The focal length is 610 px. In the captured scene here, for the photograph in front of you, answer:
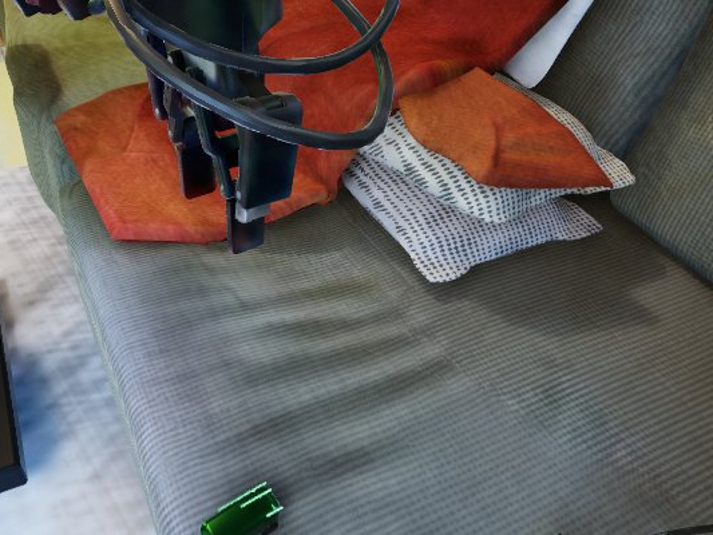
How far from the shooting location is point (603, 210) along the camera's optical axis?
0.84 m

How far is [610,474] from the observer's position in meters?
0.52

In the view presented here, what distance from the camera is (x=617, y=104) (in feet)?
2.58

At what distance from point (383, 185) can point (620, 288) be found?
296 mm

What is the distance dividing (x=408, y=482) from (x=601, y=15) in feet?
2.07

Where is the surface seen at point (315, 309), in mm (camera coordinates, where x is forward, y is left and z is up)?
(627, 43, -43)

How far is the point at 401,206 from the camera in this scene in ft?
2.29

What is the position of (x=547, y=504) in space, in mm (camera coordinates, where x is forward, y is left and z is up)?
(494, -152, -189)

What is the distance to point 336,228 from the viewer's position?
2.481ft

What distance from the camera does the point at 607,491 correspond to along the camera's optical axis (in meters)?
0.51

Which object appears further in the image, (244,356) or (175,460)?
(244,356)

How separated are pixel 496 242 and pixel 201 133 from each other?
449 millimetres

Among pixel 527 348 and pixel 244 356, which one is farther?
pixel 527 348

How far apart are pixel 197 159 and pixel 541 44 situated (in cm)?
49.7

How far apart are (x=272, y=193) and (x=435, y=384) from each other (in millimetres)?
322

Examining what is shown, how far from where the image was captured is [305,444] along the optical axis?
49.4cm

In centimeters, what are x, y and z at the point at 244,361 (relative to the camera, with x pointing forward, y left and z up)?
(55.3, 10.3, -8.6)

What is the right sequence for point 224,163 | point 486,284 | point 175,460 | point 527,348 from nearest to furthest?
point 224,163 < point 175,460 < point 527,348 < point 486,284

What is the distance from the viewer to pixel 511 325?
2.104 ft

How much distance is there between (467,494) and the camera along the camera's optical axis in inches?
19.23

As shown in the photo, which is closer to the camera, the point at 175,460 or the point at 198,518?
the point at 198,518

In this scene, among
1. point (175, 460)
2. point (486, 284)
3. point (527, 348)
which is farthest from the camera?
point (486, 284)

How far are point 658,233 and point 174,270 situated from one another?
1.894 ft
